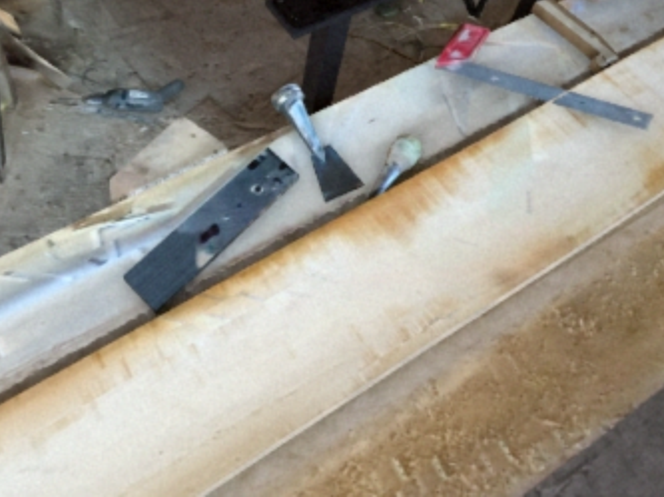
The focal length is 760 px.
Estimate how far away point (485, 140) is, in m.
1.036
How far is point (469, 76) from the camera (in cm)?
113.7
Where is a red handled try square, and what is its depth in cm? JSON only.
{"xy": [467, 40], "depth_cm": 120.1}
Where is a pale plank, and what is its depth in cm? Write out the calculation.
Position in the image: (204, 366)
Edge pixels: (315, 229), (393, 371)
Size in the image = sqrt((393 - 315)^2 + (371 - 229)^2) = 162 px
Actual size: about 19.6 cm
Distance = focal length * actual size / size in the image = 760 * 19.6 / 162 = 92.0 cm
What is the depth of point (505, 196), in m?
0.991
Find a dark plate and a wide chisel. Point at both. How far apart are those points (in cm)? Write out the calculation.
Dark plate: pixel (228, 204), depth: about 99.7 cm
Wide chisel: pixel (332, 188), depth: about 103.5 cm
Difference across the image: about 14.0 cm
Depth difference = 103.5 - 99.7 = 3.8 cm
Distance = sqrt(difference across the image^2 + depth difference^2) = sqrt(14.0^2 + 3.8^2) = 14.5 cm
